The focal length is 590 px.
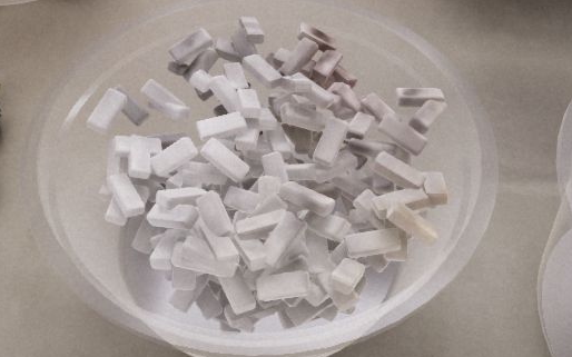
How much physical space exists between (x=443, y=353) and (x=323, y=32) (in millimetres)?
110

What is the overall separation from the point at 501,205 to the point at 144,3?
19.0cm

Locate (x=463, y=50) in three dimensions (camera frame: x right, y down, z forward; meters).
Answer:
(0.080, -0.058, 0.269)

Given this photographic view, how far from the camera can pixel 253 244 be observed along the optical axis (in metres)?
0.148

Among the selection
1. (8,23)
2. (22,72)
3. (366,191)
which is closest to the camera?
(366,191)

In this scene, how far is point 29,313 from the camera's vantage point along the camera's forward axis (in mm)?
187

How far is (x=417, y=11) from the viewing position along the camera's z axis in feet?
0.940

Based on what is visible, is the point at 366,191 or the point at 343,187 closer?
the point at 366,191

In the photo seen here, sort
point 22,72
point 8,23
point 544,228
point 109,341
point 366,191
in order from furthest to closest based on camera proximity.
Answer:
point 8,23
point 22,72
point 544,228
point 109,341
point 366,191

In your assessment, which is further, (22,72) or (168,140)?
(22,72)

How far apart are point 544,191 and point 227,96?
0.415 ft

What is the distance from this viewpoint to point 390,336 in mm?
185

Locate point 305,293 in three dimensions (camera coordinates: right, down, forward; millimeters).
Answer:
(5, 28, 141)

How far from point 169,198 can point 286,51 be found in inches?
2.91

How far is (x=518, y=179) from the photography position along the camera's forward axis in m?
0.225

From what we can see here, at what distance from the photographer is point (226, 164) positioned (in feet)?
0.541

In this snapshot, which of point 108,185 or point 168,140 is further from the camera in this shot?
point 168,140

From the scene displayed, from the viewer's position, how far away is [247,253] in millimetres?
145

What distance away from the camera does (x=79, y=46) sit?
26.7 cm

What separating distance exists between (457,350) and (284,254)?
0.245 ft

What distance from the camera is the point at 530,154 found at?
23.2cm

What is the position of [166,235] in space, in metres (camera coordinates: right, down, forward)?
(-0.032, 0.015, 0.155)

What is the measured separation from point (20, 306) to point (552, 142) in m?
0.205
